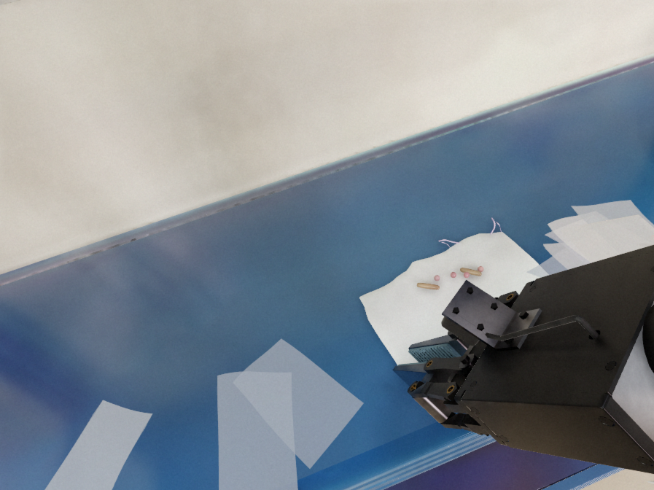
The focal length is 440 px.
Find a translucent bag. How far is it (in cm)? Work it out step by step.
Pixel: (269, 435)
Edge pixels: (218, 437), (293, 436)
Apparent span = √((293 - 218)² + (437 - 436)²) = 75 px
Actual span ≈ 6.7 cm
Depth = focal length · actual span / apparent span = 440 · 6.7 / 75 = 39.3 cm
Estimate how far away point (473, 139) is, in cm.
60.0
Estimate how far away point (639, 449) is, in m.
0.16
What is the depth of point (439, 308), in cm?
43.8
